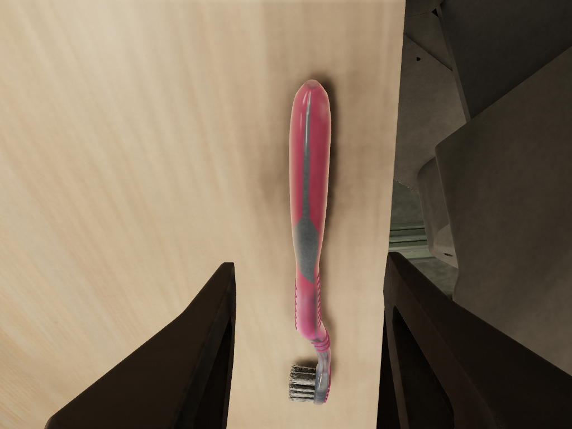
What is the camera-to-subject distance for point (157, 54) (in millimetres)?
136

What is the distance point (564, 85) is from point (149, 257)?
0.995ft

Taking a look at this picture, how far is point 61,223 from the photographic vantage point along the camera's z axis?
7.30 inches

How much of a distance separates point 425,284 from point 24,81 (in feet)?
0.341

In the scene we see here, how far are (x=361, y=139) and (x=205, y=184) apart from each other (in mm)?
46

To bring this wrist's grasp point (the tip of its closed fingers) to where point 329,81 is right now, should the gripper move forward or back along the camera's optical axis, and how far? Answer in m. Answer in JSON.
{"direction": "back", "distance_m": 0.021}

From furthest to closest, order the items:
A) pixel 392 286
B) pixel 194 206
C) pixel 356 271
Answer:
pixel 356 271 → pixel 194 206 → pixel 392 286

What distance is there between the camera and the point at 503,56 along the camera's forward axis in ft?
1.530

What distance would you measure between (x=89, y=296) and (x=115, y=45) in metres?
0.114

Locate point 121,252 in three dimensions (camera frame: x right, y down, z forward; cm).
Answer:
(-5.4, 1.2, 19.8)

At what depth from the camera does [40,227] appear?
0.614 ft

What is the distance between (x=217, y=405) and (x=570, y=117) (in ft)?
1.032

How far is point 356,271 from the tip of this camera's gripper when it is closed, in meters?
0.047

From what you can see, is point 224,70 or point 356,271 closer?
point 224,70

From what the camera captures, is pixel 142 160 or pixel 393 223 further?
pixel 393 223

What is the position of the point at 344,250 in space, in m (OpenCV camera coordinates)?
(0.019, 0.012, 0.197)

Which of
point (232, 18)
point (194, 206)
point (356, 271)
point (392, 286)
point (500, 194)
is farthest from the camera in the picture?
point (500, 194)

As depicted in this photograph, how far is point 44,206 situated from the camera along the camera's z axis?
17.9 cm

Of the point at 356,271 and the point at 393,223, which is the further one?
the point at 393,223

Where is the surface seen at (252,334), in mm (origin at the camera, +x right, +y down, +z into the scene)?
(-14, 48, 244)

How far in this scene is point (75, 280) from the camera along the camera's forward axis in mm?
211

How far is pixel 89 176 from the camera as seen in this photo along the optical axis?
16.9 cm

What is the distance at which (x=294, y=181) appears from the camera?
15.4 centimetres

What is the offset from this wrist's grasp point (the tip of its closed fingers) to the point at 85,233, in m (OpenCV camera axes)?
(-0.069, -0.010, 0.026)

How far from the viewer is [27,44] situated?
13.4 centimetres

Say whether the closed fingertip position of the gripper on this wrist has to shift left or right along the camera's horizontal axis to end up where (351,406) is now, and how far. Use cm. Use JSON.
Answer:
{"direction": "right", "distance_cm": 2.6}

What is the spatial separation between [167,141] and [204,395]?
64mm
